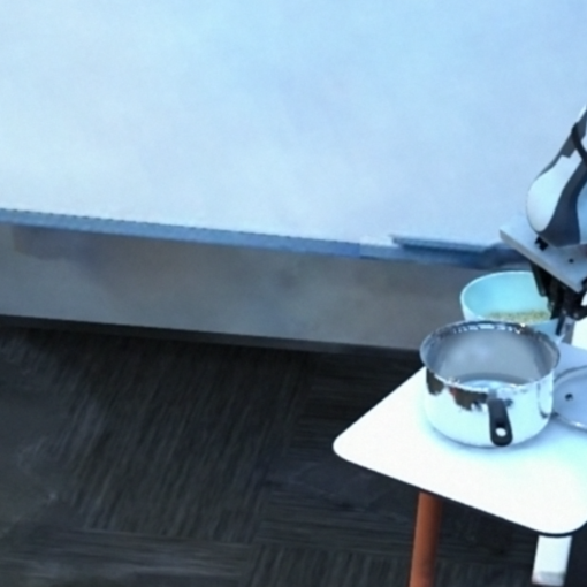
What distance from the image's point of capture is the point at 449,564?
5126mm

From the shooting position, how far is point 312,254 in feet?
18.568

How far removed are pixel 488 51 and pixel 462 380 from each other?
69.2 cm

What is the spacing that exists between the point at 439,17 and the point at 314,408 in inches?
36.52

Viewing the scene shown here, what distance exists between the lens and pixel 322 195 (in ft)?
16.468

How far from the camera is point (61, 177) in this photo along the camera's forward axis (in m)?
5.103

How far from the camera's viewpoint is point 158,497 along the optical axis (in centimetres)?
530.2

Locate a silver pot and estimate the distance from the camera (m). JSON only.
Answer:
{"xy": [511, 387], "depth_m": 4.162}

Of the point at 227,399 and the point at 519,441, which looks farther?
the point at 227,399

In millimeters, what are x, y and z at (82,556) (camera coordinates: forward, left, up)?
(5156, 325, -405)

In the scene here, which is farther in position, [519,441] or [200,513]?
[200,513]

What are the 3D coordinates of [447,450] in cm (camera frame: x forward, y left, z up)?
(422.3, -19.3, -19.8)

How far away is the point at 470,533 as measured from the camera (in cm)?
520.2

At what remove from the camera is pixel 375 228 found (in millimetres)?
5026

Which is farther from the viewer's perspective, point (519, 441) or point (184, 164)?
point (184, 164)

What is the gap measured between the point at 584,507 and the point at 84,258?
181.7 centimetres

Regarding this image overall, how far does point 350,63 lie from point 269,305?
89.7 cm

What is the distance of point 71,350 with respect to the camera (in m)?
5.718
